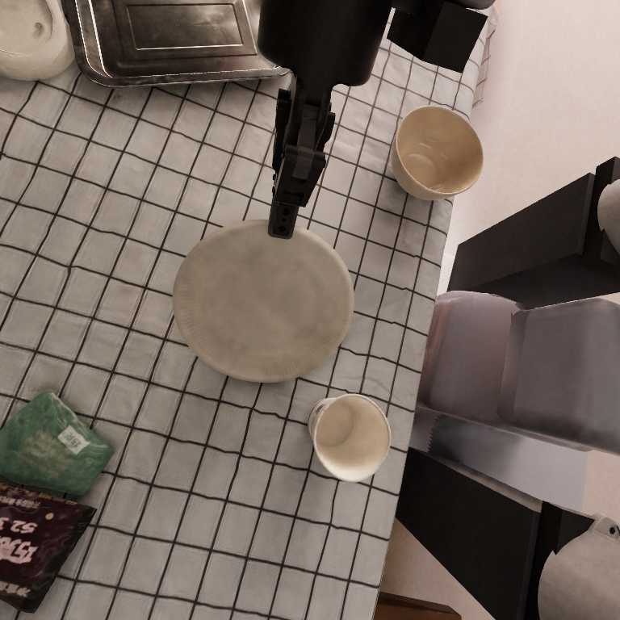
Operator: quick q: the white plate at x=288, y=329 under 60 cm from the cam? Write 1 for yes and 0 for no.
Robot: 1
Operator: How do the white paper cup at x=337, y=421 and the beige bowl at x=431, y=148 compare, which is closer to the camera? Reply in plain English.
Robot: The white paper cup, it seems.
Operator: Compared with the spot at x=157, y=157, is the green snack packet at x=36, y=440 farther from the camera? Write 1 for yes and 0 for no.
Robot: 0
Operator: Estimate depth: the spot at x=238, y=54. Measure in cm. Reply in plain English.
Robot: I'd estimate 43.1 cm.
